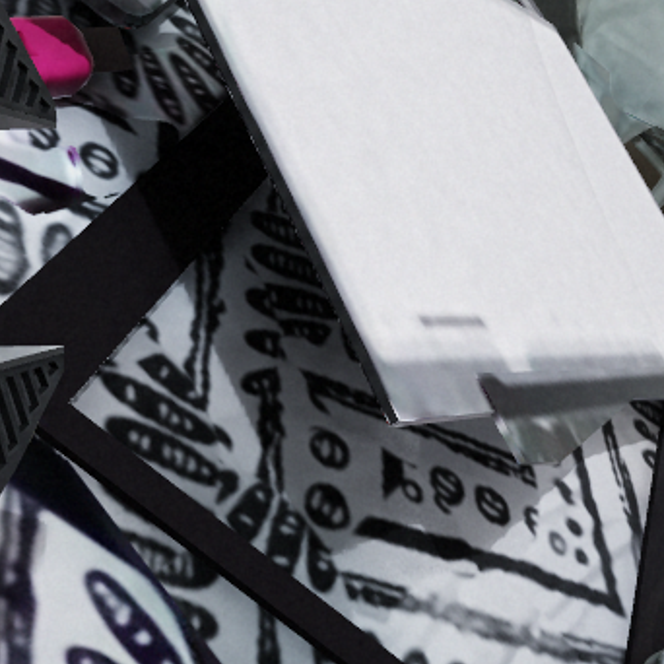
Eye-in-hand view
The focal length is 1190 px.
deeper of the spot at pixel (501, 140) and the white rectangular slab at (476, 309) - the spot at pixel (501, 140)
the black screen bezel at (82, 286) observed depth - 31.8 centimetres
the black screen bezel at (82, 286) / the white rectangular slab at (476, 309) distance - 10.3 centimetres
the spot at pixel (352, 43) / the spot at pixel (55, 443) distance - 13.6 centimetres
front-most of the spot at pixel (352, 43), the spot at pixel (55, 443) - the spot at pixel (55, 443)
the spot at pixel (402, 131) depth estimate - 32.9 centimetres
